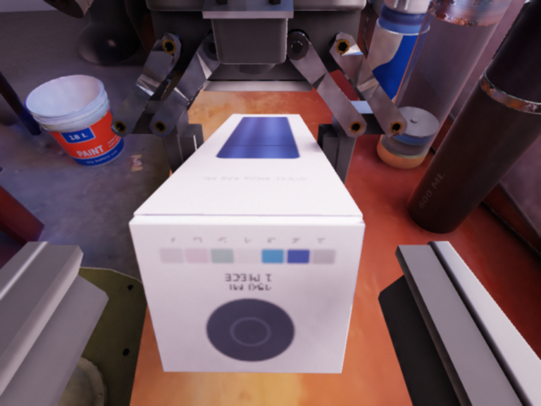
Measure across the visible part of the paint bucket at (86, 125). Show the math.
Actual size ≈ 39.0 cm
Opposite edges: (57, 78), (91, 165)
Apparent size = √((91 − 57)² + (165 − 78)²) = 93 px
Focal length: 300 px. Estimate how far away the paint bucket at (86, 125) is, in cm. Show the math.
Depth = focal length × actual size ÷ apparent size = 300 × 39.0 ÷ 93 = 125.8 cm
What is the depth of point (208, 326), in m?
0.10
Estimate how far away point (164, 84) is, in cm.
16.4
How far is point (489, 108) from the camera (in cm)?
24.0
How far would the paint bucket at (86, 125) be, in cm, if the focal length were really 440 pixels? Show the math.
Depth = focal length × actual size ÷ apparent size = 440 × 39.0 ÷ 93 = 184.5 cm
